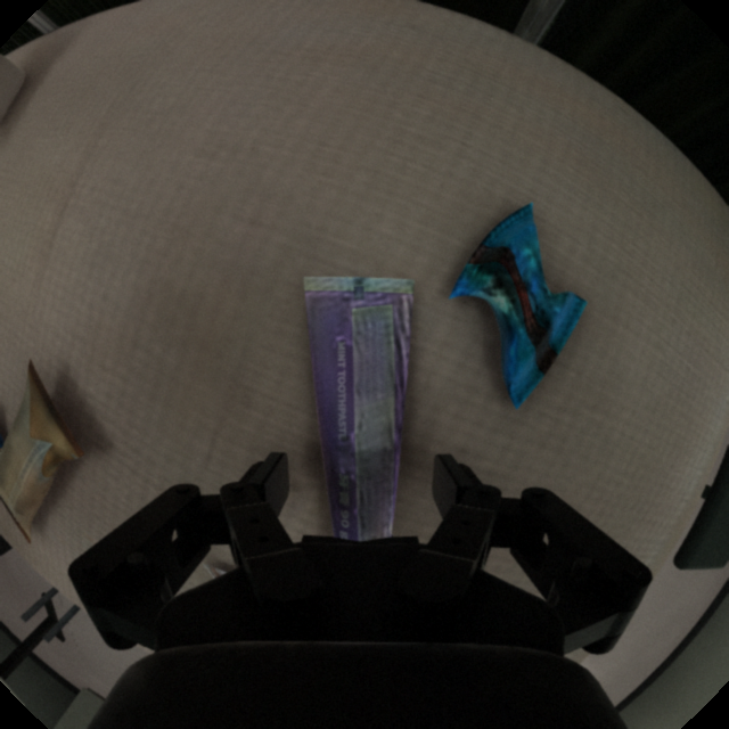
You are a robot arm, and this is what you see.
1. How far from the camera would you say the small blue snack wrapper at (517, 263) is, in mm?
134
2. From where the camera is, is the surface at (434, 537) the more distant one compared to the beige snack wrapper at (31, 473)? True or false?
False
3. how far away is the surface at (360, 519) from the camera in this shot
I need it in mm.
140
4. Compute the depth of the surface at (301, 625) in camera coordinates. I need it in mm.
47
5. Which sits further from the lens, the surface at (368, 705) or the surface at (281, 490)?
surface at (281, 490)
